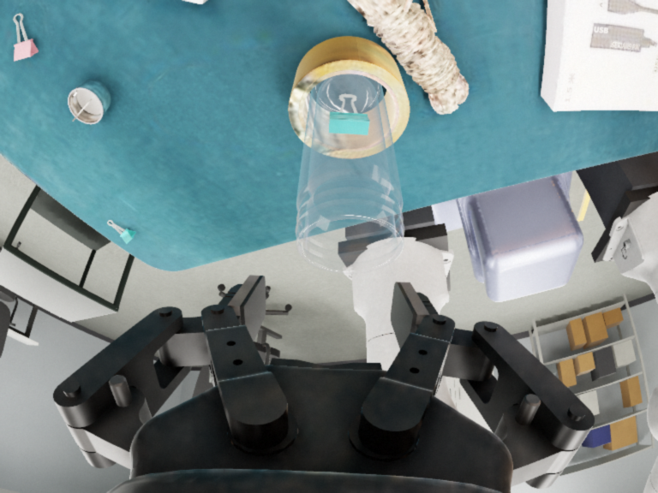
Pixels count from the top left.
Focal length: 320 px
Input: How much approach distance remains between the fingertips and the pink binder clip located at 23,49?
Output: 8.9 centimetres.
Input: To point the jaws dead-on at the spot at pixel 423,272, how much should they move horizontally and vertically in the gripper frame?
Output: Right: 13.2 centimetres, then down: 9.0 centimetres.
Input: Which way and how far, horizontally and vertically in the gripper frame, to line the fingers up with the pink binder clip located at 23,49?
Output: Left: 33.5 centimetres, then up: 22.3 centimetres.
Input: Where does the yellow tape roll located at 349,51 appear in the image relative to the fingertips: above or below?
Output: Above.
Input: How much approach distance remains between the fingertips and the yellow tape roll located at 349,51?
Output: 10.7 centimetres.
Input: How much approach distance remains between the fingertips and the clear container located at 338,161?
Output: 4.1 centimetres.
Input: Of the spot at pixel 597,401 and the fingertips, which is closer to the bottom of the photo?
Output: The spot at pixel 597,401.
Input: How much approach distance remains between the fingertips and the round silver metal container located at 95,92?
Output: 13.8 centimetres.
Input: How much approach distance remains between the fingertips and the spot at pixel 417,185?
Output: 26.2 centimetres.
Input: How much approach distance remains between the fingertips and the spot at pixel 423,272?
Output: 28.6 centimetres.
